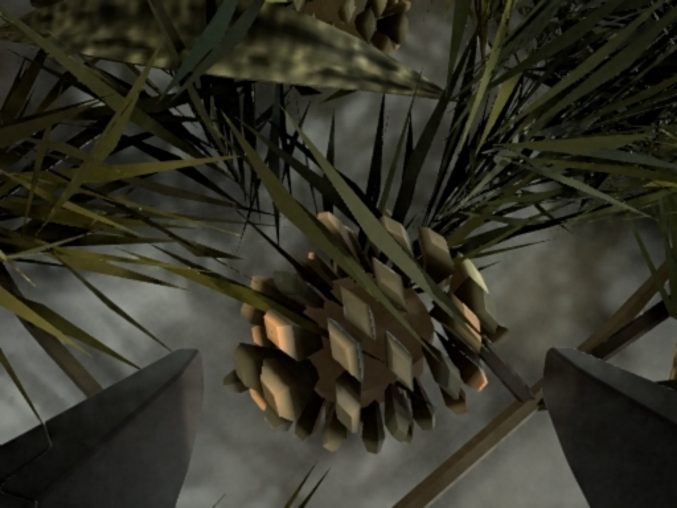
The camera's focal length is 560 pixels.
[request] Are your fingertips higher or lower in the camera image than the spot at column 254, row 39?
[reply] lower
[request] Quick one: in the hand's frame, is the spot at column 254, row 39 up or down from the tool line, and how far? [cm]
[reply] up: 6.2
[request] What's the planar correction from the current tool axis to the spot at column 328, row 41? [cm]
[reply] left: 0.8, then up: 6.1
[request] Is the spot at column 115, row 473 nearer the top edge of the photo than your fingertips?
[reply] no
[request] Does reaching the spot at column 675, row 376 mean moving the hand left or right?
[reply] right
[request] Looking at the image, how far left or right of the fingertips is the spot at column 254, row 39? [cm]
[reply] left: 2.3
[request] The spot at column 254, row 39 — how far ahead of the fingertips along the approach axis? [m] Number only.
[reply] 0.026
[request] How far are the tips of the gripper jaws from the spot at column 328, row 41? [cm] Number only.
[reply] 6.7
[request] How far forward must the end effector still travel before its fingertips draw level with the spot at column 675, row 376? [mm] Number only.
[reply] 10
